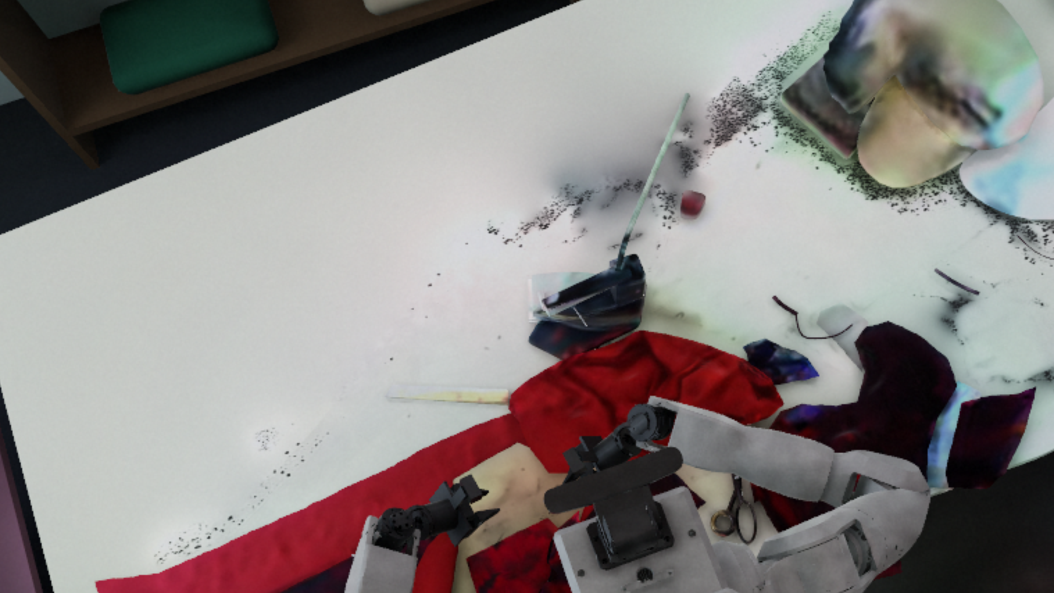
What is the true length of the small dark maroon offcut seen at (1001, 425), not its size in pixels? About 0.20 m.
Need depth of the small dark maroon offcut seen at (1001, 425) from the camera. It's about 1.98 m away.
